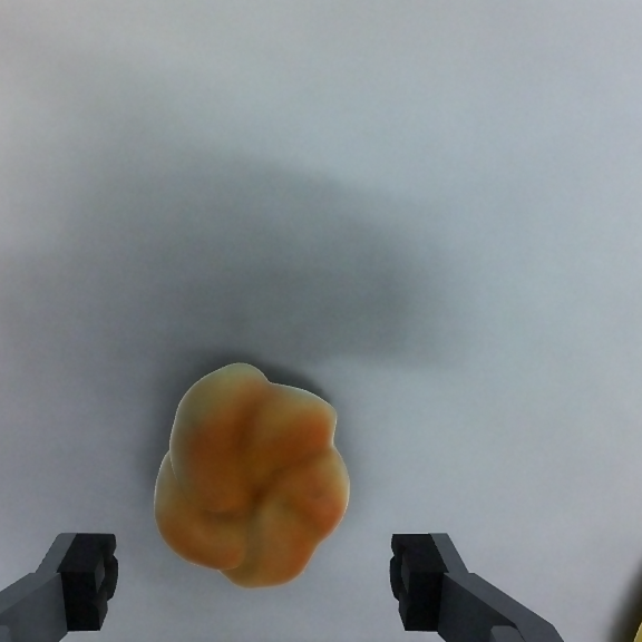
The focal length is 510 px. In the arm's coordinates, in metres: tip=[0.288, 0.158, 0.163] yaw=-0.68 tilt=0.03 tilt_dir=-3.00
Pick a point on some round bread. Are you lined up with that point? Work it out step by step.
Round bread: pixel (231, 450)
Going straight down, the gripper lands at: (260, 436)
Gap right in the image ≈ -0.011 m
Gap up in the image ≈ -0.007 m
Image right, in the arm's axes = (cos(yaw), sin(yaw)) = (cos(-0.68), sin(-0.68)) = (0.778, -0.629)
Image up, in the arm's axes = (-sin(yaw), cos(yaw)) = (0.629, 0.778)
Move = gap right × image right + gap up × image up = -0.011 × (0.778, -0.629) + (-0.007) × (0.629, 0.778) = (-0.013, 0.001) m
New position = tip + move = (0.288, 0.158) + (-0.013, 0.001) = (0.275, 0.159) m
Distance to move = √((-0.013)² + 0.001²) = 0.013 m
Lined up (within 0.02 m)? 0.013 < 0.02, so yes
